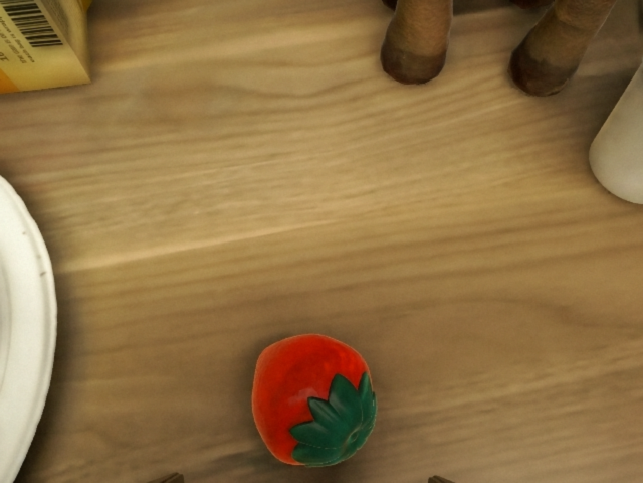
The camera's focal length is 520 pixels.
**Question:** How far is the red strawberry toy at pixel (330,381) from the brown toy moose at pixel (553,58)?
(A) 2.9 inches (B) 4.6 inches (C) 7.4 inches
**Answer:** C

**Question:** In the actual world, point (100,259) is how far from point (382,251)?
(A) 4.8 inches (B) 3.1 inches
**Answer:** A

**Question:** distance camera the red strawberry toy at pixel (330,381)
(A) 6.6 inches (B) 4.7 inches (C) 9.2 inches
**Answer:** A

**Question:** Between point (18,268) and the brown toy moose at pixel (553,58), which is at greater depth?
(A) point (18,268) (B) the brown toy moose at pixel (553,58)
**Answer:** B

